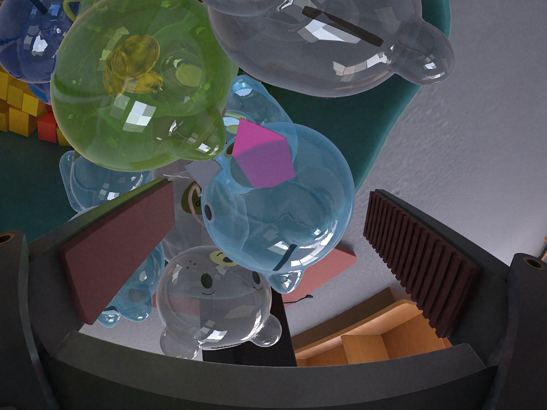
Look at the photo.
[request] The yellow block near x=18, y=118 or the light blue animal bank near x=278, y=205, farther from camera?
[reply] The yellow block.
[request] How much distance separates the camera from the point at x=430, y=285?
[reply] Approximately 5.9 cm.
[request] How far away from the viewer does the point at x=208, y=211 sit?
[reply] Approximately 11.7 cm.
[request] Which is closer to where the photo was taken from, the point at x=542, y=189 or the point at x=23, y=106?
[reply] The point at x=23, y=106.
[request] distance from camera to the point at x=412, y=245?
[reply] Approximately 7.1 cm.
